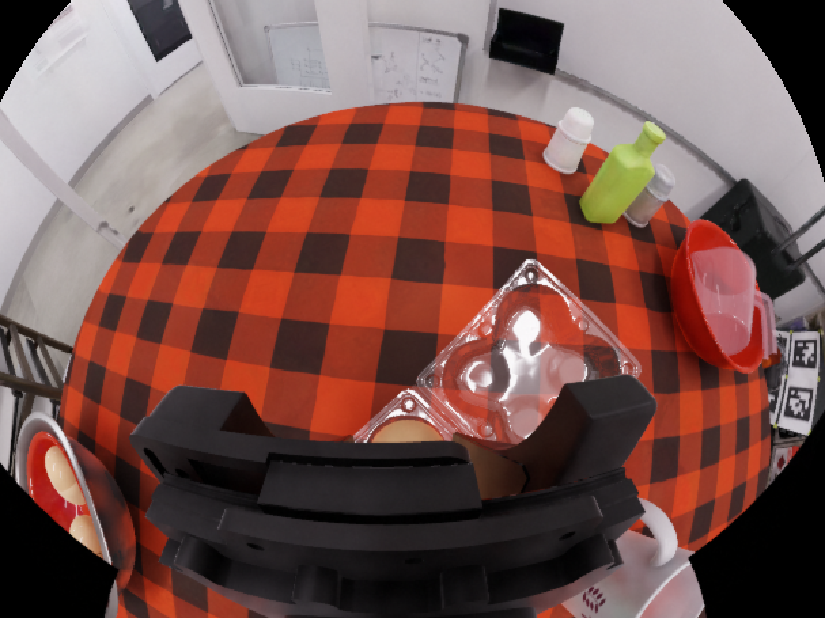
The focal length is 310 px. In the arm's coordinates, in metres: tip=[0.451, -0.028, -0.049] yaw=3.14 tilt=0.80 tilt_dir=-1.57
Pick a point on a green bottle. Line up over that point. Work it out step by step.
Green bottle: pixel (628, 181)
Going straight down, the gripper lands at: (403, 436)
Offset right in the image ≈ 0.201 m
Offset up in the image ≈ 0.177 m
Image right, in the arm's axes = (cos(yaw), sin(yaw)) = (cos(3.14), sin(3.14)) = (-1.000, 0.002)
Image up, in the arm's axes = (-sin(yaw), cos(yaw)) = (-0.002, -1.000)
Move = offset right · image right + offset up · image up = 0.201 · (-1.000, 0.002) + 0.177 · (-0.002, -1.000) = (-0.201, -0.177) m
Goal = tip + move = (0.451, -0.028) + (-0.201, -0.177) = (0.250, -0.205) m
Length of the move = √((-0.201)² + (-0.177)²) = 0.268 m
Lined up before the move (within 0.02 m)? 0.268 ≥ 0.02, so no
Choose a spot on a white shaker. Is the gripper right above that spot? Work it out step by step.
White shaker: pixel (567, 159)
Going straight down, the gripper lands at: (403, 436)
Offset right in the image ≈ 0.183 m
Offset up in the image ≈ 0.247 m
Image right, in the arm's axes = (cos(yaw), sin(yaw)) = (cos(3.14), sin(3.14)) = (-1.000, 0.002)
Image up, in the arm's axes = (-sin(yaw), cos(yaw)) = (-0.002, -1.000)
Move = offset right · image right + offset up · image up = 0.183 · (-1.000, 0.002) + 0.247 · (-0.002, -1.000) = (-0.183, -0.247) m
Goal = tip + move = (0.451, -0.028) + (-0.183, -0.247) = (0.268, -0.275) m
Length of the move = √((-0.183)² + (-0.247)²) = 0.307 m
Lined up (within 0.02 m)? 0.307 ≥ 0.02, so no
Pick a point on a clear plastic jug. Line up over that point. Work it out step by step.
Clear plastic jug: pixel (716, 280)
Going straight down, the gripper lands at: (403, 436)
Offset right in the image ≈ 0.297 m
Offset up in the image ≈ 0.089 m
Image right, in the arm's axes = (cos(yaw), sin(yaw)) = (cos(3.14), sin(3.14)) = (-1.000, 0.002)
Image up, in the arm's axes = (-sin(yaw), cos(yaw)) = (-0.002, -1.000)
Move = offset right · image right + offset up · image up = 0.297 · (-1.000, 0.002) + 0.089 · (-0.002, -1.000) = (-0.297, -0.088) m
Goal = tip + move = (0.451, -0.028) + (-0.297, -0.088) = (0.154, -0.116) m
Length of the move = √((-0.297)² + (-0.088)²) = 0.310 m
Lined up before the move (within 0.02 m)? 0.310 ≥ 0.02, so no
